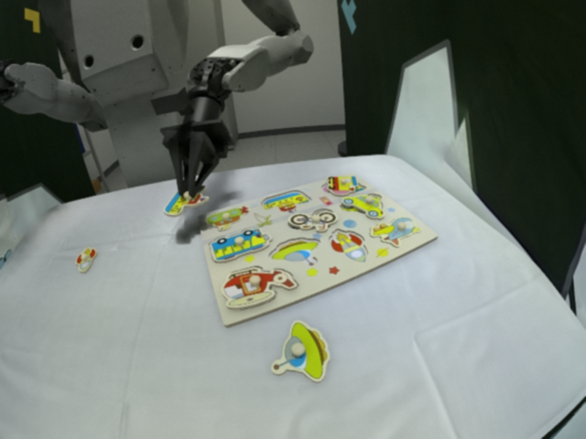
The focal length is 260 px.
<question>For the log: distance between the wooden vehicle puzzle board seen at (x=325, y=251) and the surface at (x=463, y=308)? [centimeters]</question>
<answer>18.0</answer>
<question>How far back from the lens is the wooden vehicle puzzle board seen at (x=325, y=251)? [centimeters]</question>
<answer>31.8</answer>
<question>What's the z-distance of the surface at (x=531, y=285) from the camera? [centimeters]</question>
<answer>23.1</answer>
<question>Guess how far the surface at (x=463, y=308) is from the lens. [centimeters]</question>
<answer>23.1</answer>
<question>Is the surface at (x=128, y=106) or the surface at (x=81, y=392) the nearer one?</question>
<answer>surface at (x=81, y=392)</answer>
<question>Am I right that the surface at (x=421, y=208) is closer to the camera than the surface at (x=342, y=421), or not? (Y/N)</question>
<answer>N</answer>
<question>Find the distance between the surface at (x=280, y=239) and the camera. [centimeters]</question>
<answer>34.5</answer>
